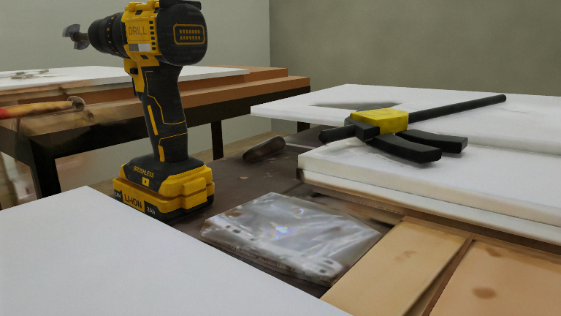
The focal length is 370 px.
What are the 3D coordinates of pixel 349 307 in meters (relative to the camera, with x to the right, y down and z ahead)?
(0.049, 0.105, 0.260)

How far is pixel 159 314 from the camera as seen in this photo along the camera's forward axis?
23.4 cm

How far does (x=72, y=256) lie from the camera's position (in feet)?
0.978

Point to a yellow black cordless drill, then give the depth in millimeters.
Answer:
(168, 194), 389 millimeters

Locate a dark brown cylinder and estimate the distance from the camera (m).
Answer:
[248,155], 0.595 m

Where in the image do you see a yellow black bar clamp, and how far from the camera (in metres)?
[412, 145], 0.406 metres

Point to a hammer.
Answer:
(35, 111)

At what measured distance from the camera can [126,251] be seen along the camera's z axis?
0.305 metres

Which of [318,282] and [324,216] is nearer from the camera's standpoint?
[318,282]

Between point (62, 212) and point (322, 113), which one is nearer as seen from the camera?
point (62, 212)

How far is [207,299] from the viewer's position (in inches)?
9.73

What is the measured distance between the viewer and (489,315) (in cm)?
25.1

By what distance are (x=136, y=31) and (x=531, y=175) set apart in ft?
1.355

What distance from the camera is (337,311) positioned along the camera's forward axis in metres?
0.235

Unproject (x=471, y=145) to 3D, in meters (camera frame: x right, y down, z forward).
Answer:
(0.242, -0.015, 0.468)

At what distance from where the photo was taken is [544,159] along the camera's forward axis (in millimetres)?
412

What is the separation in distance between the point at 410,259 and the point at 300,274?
3.73 inches

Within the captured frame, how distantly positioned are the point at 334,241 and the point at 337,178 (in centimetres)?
8.4

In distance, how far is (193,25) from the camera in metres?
0.352

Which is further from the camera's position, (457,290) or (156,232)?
(156,232)

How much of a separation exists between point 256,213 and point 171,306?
18.1 cm

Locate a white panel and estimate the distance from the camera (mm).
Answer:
(434, 205), 356 mm

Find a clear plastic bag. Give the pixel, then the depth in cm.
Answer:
(285,236), 36.3 cm
